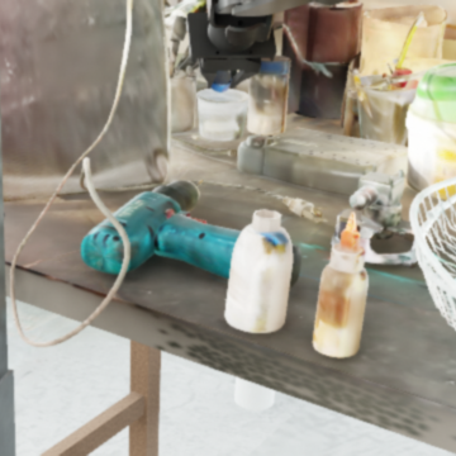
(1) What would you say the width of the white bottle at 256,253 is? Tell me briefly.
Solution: Close to 1.9 inches.
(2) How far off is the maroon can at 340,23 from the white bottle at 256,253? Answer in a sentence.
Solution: My estimate is 26.6 inches.
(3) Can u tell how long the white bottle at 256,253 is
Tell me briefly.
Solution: Probably 3.9 inches.
